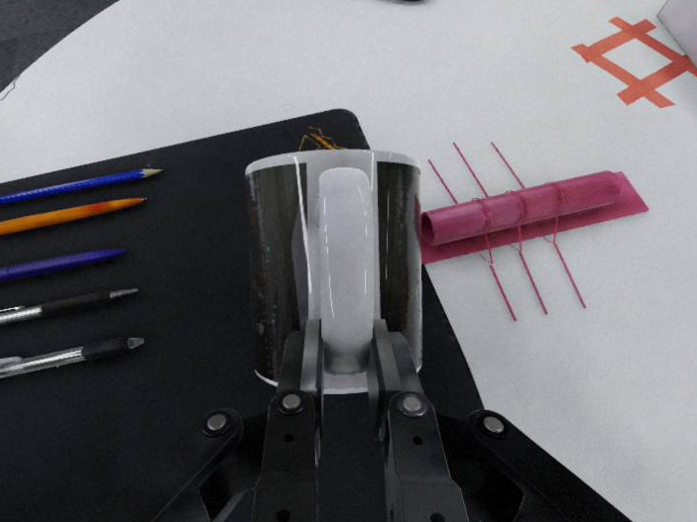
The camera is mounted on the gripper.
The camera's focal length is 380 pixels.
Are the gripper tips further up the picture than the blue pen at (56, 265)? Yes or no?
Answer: No.
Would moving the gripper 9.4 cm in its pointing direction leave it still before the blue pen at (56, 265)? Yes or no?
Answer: yes
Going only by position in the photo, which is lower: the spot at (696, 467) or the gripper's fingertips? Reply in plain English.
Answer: In the photo, the spot at (696, 467) appears lower than the gripper's fingertips.
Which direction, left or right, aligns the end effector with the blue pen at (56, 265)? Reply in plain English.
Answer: Going by the photo, left.
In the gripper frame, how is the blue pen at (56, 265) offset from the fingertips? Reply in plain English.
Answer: It's 22.0 cm left, 4.5 cm down and 14.9 cm forward.
